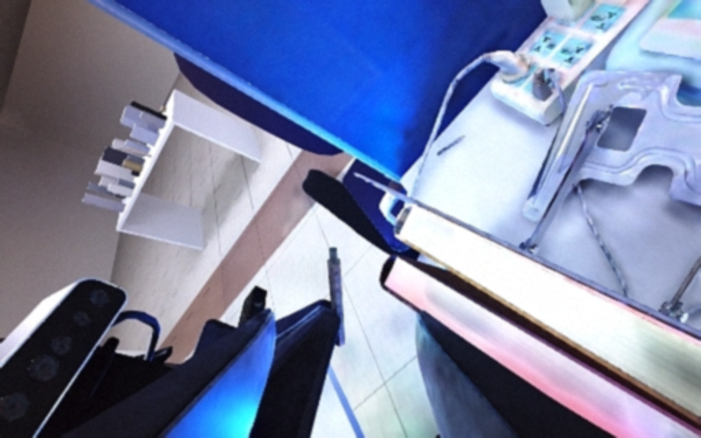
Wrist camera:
Tell me the distance from the camera to the thick book at [566, 303]. Use inches. Reply in plain English. The distance between the camera and the thick book at [566, 303] comes out to 5.3 inches.
Looking at this photo, what's the depth of the point at [536, 279], in inches? Reply in plain English. The camera sees the point at [536, 279] at a depth of 5.7 inches.
Would you say the point at [238, 375] is behind the point at [605, 212], depth-wise, from the camera's view? Return a boolean. false
Pick the nearer of the point at [412, 164] and the point at [542, 169]. Reply in plain English. When the point at [412, 164] and the point at [542, 169] are compared by distance to the camera, the closer is the point at [542, 169].
Of the point at [630, 137] and the point at [449, 136], which lies nearer to the camera? Reply in plain English. Depth-wise, of the point at [630, 137] and the point at [449, 136], the nearer is the point at [630, 137].
Please estimate how far the thick book at [566, 303] lies from the point at [542, 169]. Use inches. Reply in plain English. Straight-line distance, the thick book at [566, 303] to the point at [542, 169]: 11.0 inches.
